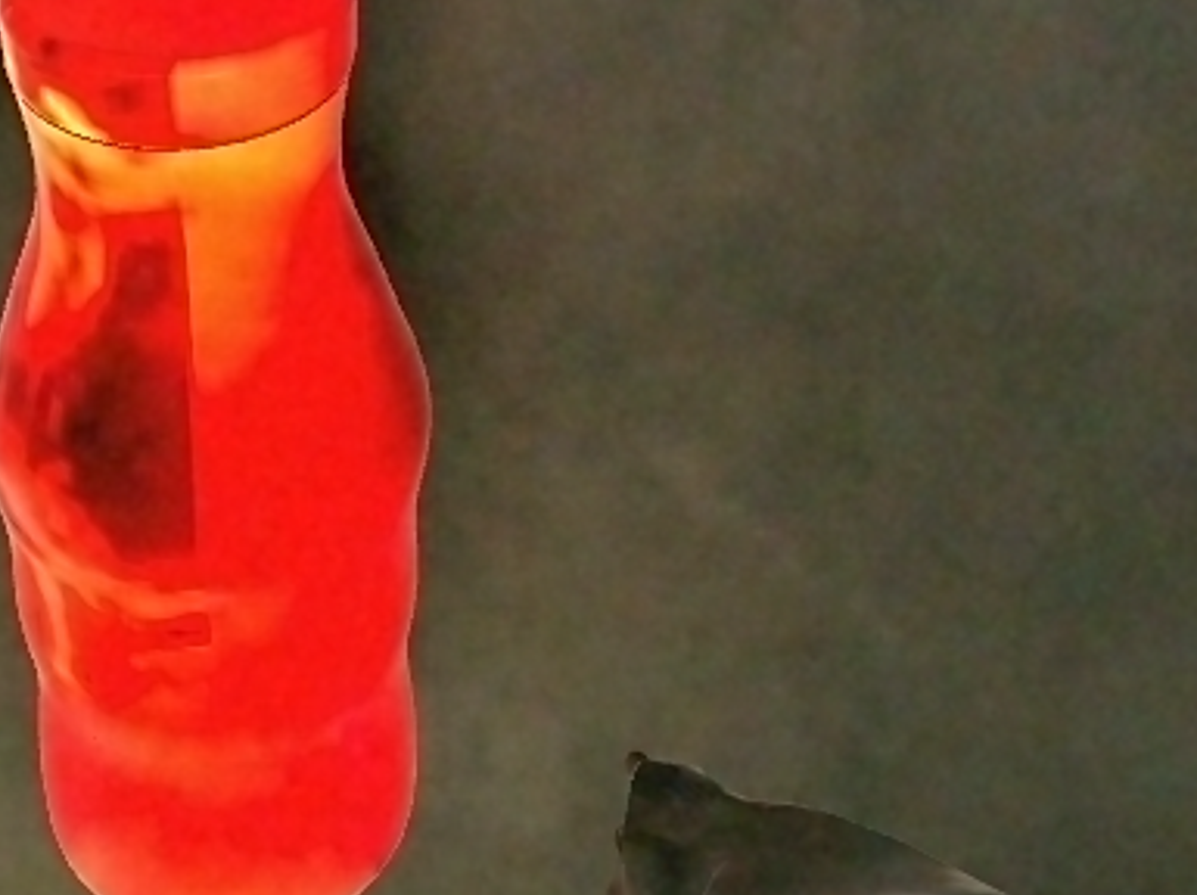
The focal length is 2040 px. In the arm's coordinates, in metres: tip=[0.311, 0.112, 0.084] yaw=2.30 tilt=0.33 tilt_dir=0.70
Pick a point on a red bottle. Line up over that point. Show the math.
Red bottle: at (153, 334)
Where the gripper would land: (167, 559)
Error right in the picture ≈ -0.001 m
Error up in the picture ≈ 0.014 m
Picture right, in the arm's axes = (cos(yaw), sin(yaw)) = (cos(2.30), sin(2.30)) = (-0.666, 0.746)
Picture up, in the arm's axes = (-sin(yaw), cos(yaw)) = (-0.746, -0.666)
Move = error right × picture right + error up × picture up = -0.001 × (-0.666, 0.746) + 0.014 × (-0.746, -0.666) = (-0.010, -0.010) m
New position = tip + move = (0.311, 0.112) + (-0.010, -0.010) = (0.301, 0.102) m
Length of the move = √((-0.010)² + (-0.010)²) = 0.014 m
Already lined up (within 0.02 m)? 0.014 < 0.02, so yes
